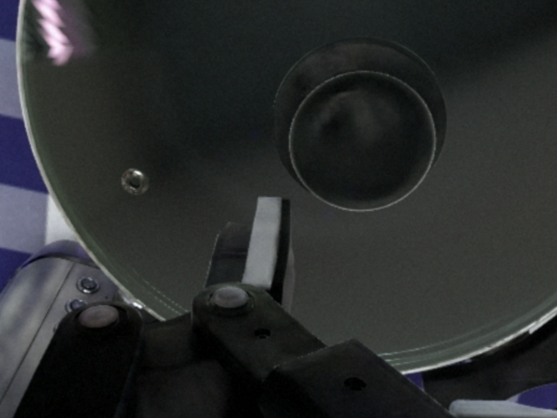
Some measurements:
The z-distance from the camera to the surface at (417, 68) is 24.9 centimetres.
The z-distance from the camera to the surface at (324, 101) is 23.6 centimetres.
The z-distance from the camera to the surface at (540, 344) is 33.2 centimetres.
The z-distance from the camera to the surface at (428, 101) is 25.3 centimetres.
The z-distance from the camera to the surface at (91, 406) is 9.2 centimetres.
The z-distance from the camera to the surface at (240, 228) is 14.7 centimetres.
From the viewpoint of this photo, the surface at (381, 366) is 9.2 centimetres away.
